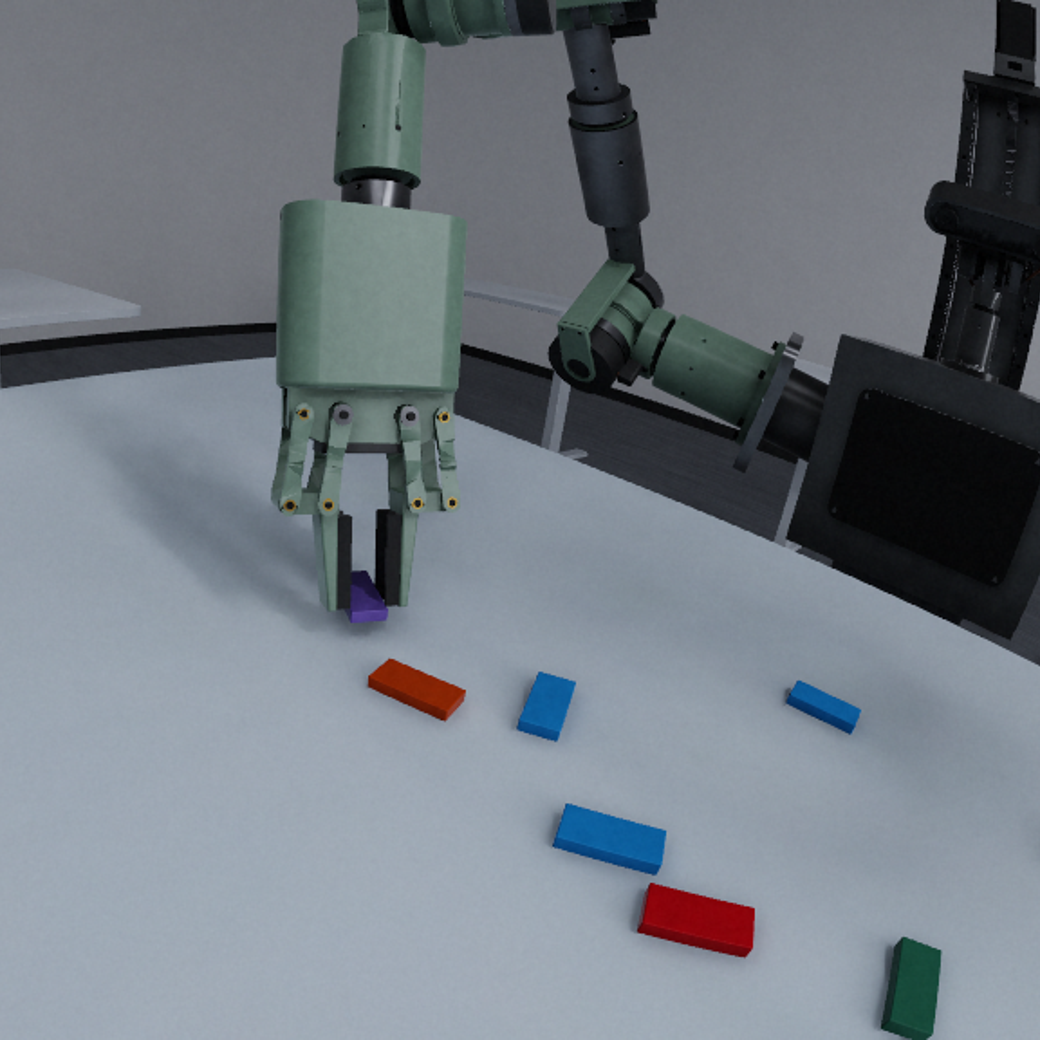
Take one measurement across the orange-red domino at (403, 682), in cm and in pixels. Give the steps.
Physical span ≈ 4.6 cm
Edge pixels: (373, 669), (458, 707)
Span in the image = √((458 − 373)² + (707 − 669)²) = 93 px
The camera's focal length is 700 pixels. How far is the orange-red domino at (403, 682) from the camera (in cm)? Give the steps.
Depth = focal length × physical span ÷ span in the image = 700 × 4.6 ÷ 93 = 34.6 cm
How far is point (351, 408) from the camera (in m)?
0.340
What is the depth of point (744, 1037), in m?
0.171
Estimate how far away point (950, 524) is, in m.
0.536
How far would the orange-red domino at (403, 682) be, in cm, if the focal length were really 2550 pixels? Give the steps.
Depth = focal length × physical span ÷ span in the image = 2550 × 4.6 ÷ 93 = 126.1 cm
